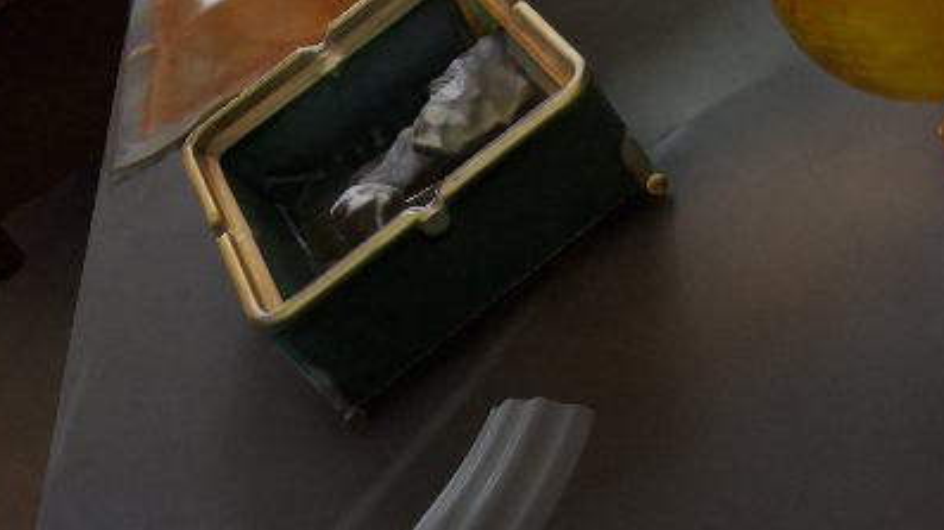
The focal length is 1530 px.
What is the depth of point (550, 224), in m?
0.423
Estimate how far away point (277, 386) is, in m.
0.466
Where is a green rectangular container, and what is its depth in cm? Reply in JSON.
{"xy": [269, 234], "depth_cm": 47.6}
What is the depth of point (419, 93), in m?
0.505
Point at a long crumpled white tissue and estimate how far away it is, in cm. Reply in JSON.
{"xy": [488, 91], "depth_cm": 45.5}
